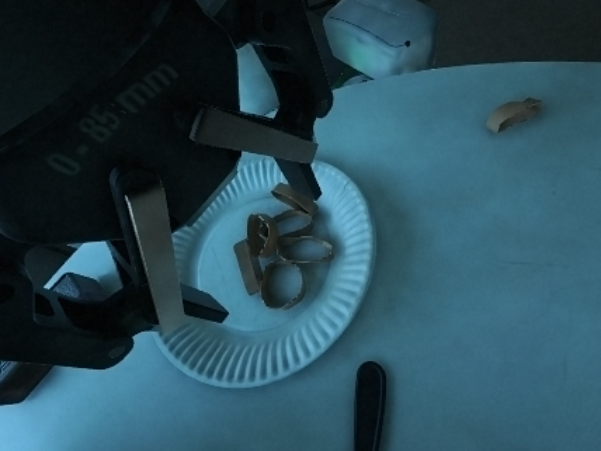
Q: Work out how far the black plastic knife at (365, 395) is from the rubber band at (240, 250).
(1) 6.0 in (2) 12.1 in
A: 1
Q: The black plastic knife at (365, 395) vs point (47, 305): is the first one farther from the camera?
(1) Yes (2) No
A: 1
Q: Could you estimate how far the rubber band at (240, 250) is from the camera?
(1) 16.3 in (2) 9.1 in
A: 2
Q: closer one? point (190, 41) / point (83, 382)
(1) point (190, 41) (2) point (83, 382)
A: 1
Q: For point (485, 351) and point (49, 443), which is farther from the camera?
(1) point (49, 443) (2) point (485, 351)
A: 1
